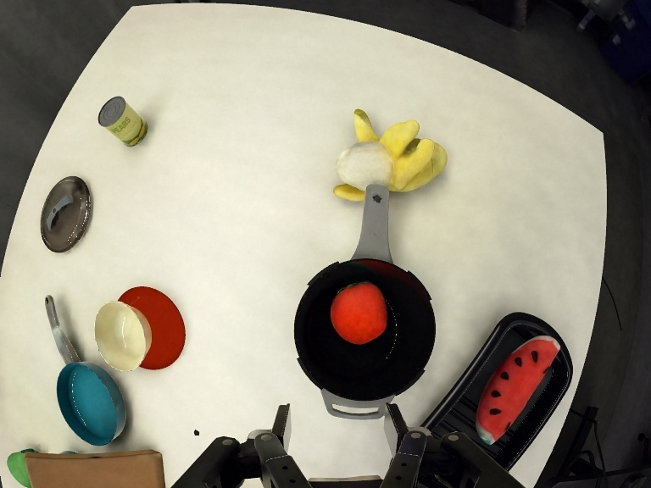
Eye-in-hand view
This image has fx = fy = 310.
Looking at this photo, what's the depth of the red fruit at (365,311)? 0.260 m from the camera.
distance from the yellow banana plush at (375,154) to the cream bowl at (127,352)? They're about 0.351 m apart.
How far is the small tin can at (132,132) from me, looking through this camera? Close to 0.322 m.
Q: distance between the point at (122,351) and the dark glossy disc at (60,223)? Just about 0.201 m.
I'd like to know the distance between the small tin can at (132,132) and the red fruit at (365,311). About 0.350 m apart.
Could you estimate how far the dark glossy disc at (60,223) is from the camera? Maybe 0.316 m.
